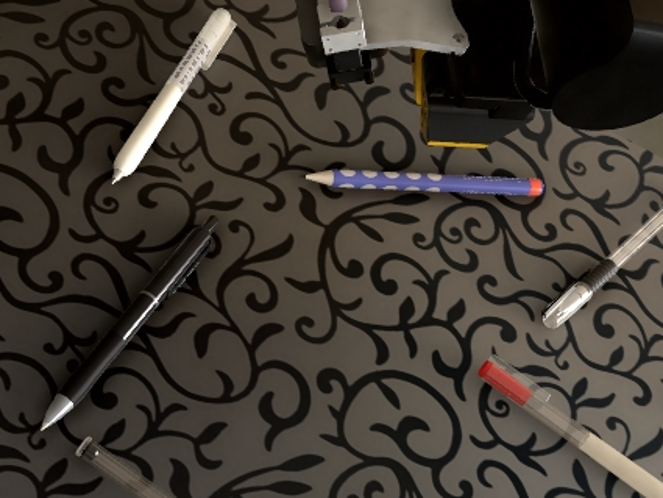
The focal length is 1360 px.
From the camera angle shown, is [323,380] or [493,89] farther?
[323,380]

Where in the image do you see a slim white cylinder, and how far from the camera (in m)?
[133,155], 0.725 m

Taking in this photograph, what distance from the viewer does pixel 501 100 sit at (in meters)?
0.648

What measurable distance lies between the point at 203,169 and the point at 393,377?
0.155 metres

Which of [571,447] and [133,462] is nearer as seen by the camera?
[133,462]

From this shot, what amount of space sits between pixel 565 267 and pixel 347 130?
0.153 metres

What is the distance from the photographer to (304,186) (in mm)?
768

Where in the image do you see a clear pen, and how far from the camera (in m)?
[577,292], 0.784 m

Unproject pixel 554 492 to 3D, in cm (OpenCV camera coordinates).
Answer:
(12.0, 13.1, 73.1)

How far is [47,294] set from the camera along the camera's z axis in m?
0.684

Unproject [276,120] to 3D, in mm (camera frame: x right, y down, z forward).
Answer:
(-31, -74, 783)

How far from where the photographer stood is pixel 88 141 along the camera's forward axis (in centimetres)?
73.3

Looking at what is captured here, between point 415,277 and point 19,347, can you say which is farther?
point 415,277

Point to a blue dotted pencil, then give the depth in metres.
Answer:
[471, 186], 0.798 metres

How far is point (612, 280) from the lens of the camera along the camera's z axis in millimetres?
813

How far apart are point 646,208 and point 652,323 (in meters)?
0.081

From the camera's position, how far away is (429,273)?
0.770 metres

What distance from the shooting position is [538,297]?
78.8cm

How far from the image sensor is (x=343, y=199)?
0.773 m

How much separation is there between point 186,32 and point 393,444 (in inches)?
10.57
